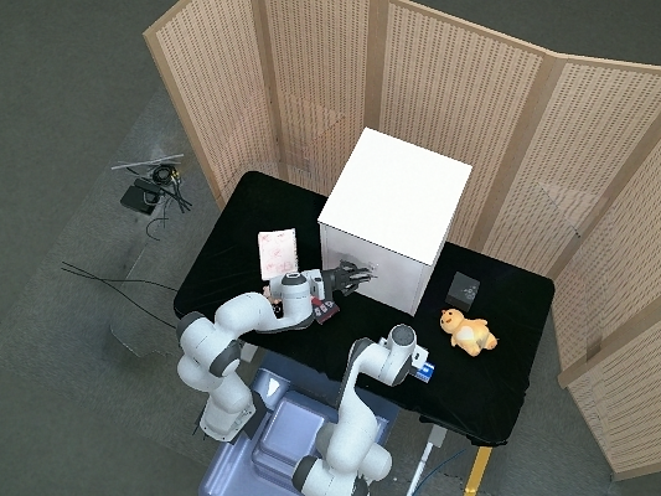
What's the camera's distance to the white spiral sketchbook at x=283, y=246? [meters] Number only.
2.88
the camera and the yellow plush toy at x=473, y=331 more than 1.7 m apart? Return a boolean.
true
please estimate depth for the white cabinet at x=382, y=216
[meters] Number only.
2.28
The dark grey box at x=460, y=298 and pixel x=624, y=107: which of them is farther from the lens?
dark grey box at x=460, y=298
How far off is pixel x=313, y=230 from whoever took this picture? [meters] Number only.
2.92
depth of pixel x=522, y=254
[meters] Number only.
3.30
